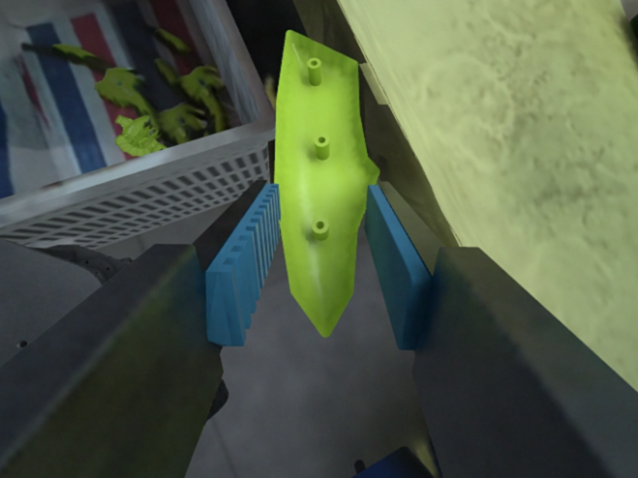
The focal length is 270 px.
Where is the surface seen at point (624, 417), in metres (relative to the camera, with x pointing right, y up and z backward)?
(0.020, -0.012, -0.018)

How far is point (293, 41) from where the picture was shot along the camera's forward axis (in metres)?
0.110

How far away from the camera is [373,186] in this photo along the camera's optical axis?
8.1cm

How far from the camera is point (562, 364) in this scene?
21 mm

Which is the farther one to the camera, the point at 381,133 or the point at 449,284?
the point at 381,133

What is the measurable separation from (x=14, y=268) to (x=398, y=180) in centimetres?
53.7

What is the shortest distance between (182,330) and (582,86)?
251mm

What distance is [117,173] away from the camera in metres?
0.406

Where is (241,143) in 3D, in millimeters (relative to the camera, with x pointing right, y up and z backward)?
(-125, 159, -440)

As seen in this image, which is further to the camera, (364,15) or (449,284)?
(364,15)

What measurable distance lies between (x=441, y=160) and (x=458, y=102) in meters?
0.039

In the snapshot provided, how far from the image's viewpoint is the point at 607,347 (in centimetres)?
14.8

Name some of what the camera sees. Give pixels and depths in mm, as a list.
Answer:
- lime-green plastic shell (311, 210): 95 mm

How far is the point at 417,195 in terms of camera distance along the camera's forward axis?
15.8 centimetres

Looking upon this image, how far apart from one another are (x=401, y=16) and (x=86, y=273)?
0.495 metres

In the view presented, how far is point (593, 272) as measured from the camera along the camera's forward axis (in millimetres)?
152

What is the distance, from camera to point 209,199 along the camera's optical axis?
0.730m

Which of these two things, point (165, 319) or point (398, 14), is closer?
point (165, 319)
